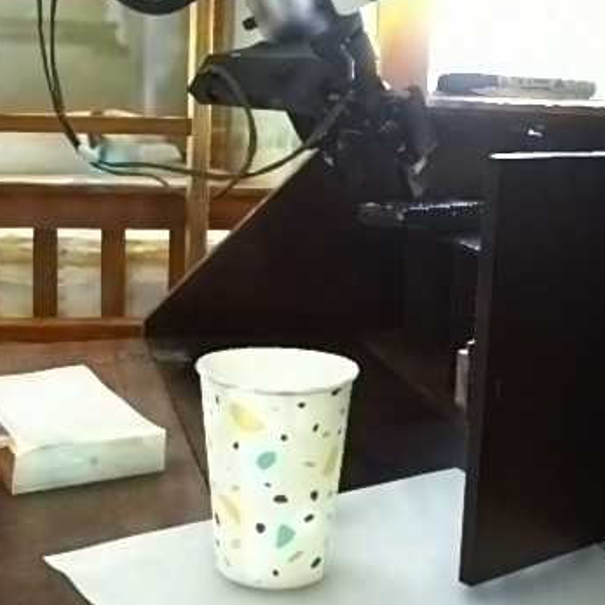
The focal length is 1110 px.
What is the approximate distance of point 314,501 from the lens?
1.892 feet

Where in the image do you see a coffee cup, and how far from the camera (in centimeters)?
(267, 461), 56.2 centimeters

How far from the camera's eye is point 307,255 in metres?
1.186

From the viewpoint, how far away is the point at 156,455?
75.6cm

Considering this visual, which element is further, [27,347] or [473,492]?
[27,347]

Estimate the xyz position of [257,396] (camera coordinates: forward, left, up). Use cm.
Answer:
(55.2, 2.3, -4.7)

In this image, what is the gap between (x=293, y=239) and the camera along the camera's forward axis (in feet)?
3.867

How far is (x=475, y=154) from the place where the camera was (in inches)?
47.50

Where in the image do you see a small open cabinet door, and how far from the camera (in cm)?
(555, 417), 61.1 cm

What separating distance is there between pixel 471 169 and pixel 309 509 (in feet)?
2.306

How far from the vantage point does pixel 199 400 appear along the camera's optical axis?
937mm

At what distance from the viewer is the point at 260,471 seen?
564 mm

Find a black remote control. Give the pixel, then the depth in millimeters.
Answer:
(466,208), 1020 millimeters

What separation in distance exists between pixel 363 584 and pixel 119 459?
218 millimetres

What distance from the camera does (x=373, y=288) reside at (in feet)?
3.972

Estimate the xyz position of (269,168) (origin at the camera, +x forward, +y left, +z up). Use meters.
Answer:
(0.800, 0.024, 0.097)

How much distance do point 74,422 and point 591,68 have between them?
2.707 feet

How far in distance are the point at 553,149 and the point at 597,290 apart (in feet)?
0.681
